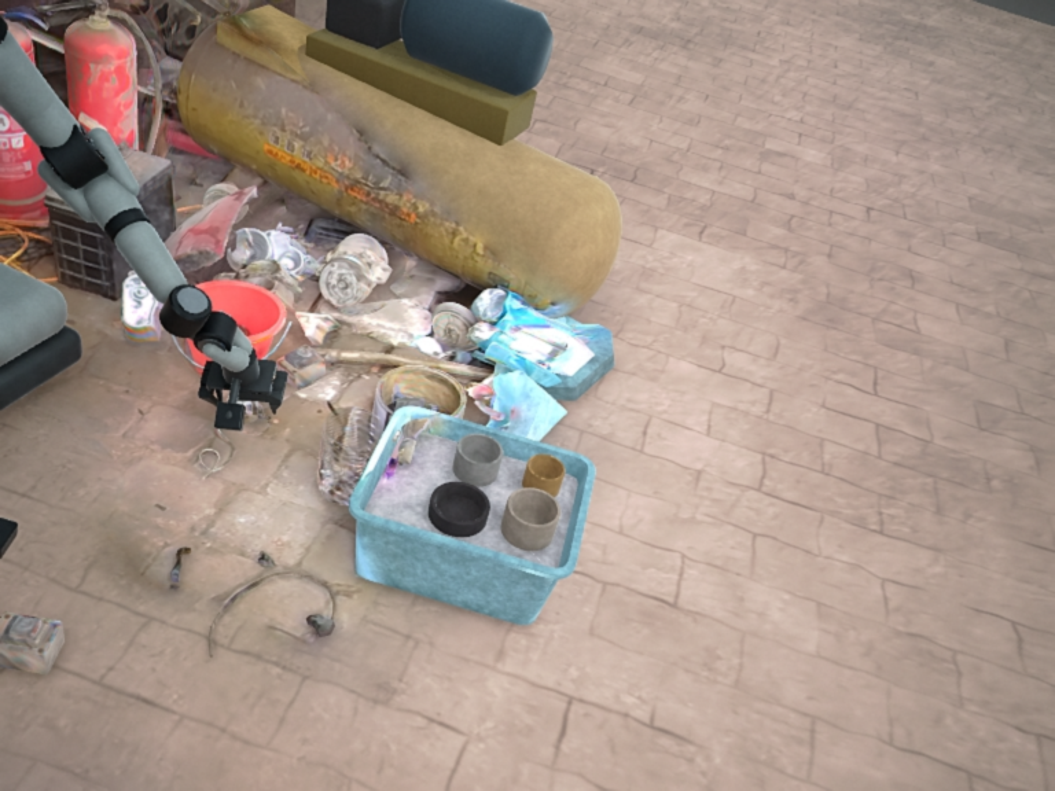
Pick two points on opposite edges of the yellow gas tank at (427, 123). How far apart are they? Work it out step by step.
Actual size ≈ 88.6 cm
Endpoints: (194, 41), (611, 188)
Apparent size = √((611 − 194)² + (188 − 41)²) = 442 px
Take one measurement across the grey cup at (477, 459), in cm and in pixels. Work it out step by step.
Actual size ≈ 7.0 cm
Endpoints: (455, 453), (499, 465)
Apparent size = √((499 − 455)² + (465 − 453)²) = 46 px
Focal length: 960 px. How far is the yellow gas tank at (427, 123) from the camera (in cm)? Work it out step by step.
Distance = focal length × actual size / apparent size = 960 × 88.6 / 442 = 192.4 cm
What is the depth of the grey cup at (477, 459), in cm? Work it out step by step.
Distance = focal length × actual size / apparent size = 960 × 7.0 / 46 = 146.1 cm
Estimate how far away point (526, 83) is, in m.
1.828
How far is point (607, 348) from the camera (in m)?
1.972
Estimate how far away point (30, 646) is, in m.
1.192
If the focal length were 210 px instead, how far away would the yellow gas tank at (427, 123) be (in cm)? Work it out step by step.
Distance = focal length × actual size / apparent size = 210 × 88.6 / 442 = 42.1 cm
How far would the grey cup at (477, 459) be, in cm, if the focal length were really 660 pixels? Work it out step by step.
Distance = focal length × actual size / apparent size = 660 × 7.0 / 46 = 100.4 cm
